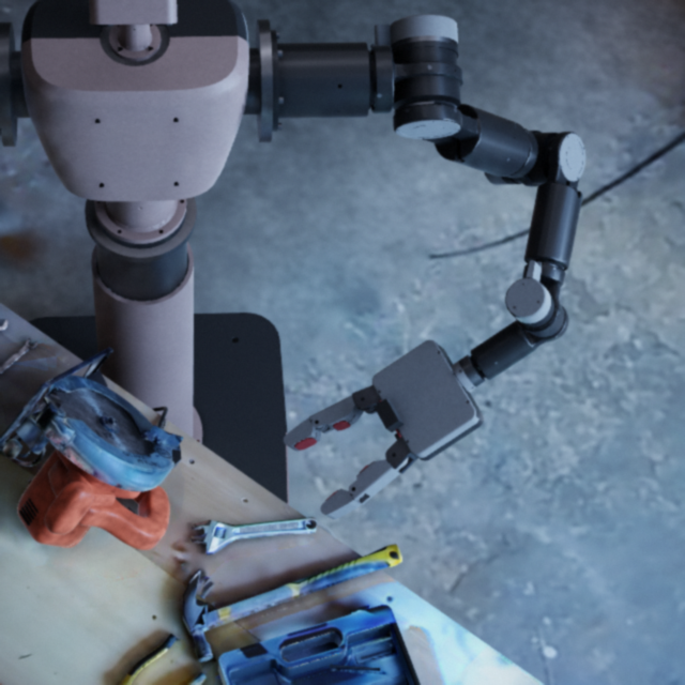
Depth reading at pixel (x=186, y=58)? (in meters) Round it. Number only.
2.9
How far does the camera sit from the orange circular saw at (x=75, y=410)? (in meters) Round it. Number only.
3.1
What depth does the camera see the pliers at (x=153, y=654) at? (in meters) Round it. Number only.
3.2
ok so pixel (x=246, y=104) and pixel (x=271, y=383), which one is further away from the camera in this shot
pixel (x=271, y=383)
